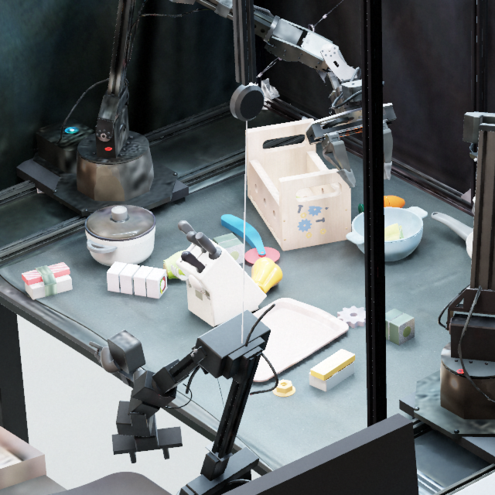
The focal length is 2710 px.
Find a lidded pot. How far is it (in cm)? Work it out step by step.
Location: (133, 255)
Edges: (87, 248), (153, 245)
Size in the image = sqrt((153 - 87)**2 + (248 - 245)**2) = 66 px
True size ~ 11.6 cm
Depth = focal length * true size / size in the image = 2710 * 11.6 / 66 = 476.3 cm
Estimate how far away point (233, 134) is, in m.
4.93
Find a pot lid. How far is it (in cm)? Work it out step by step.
Location: (116, 226)
Edges: (85, 223), (156, 223)
Size in the image = 156 - 85 = 71 px
True size ~ 11.8 cm
Depth = focal length * true size / size in the image = 2710 * 11.8 / 71 = 450.4 cm
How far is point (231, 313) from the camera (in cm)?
434.7
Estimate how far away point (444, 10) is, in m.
4.56
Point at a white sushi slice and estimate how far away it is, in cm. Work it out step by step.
Location: (124, 274)
Edges: (124, 293), (131, 264)
Size in the image = sqrt((131 - 124)**2 + (293 - 264)**2) = 30 px
True size ~ 4.9 cm
Depth = focal length * true size / size in the image = 2710 * 4.9 / 30 = 442.6 cm
